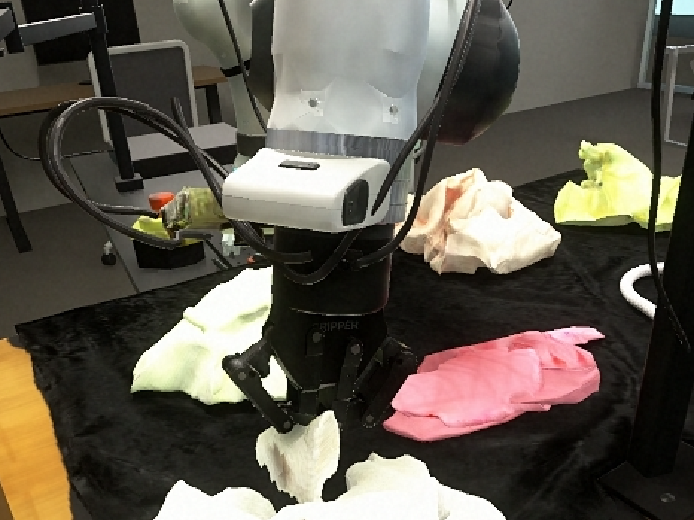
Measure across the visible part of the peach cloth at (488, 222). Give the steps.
Physical size ≈ 12.7 cm
Edges: (457, 272), (511, 188)
Size in pixels = √((511 - 457)² + (272 - 188)²) = 100 px
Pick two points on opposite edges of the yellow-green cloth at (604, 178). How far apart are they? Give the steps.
Physical size ≈ 11.3 cm
Edges: (600, 226), (608, 143)
Size in pixels = √((608 - 600)² + (226 - 143)²) = 83 px
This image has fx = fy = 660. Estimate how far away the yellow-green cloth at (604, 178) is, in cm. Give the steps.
Depth = focal length · physical size / size in pixels = 660 · 11.3 / 83 = 89.9 cm
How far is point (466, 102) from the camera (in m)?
0.433
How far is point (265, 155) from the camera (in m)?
0.362
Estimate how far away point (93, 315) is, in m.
0.757
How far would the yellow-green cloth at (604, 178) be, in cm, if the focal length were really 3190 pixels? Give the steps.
Depth = focal length · physical size / size in pixels = 3190 · 11.3 / 83 = 434.3 cm
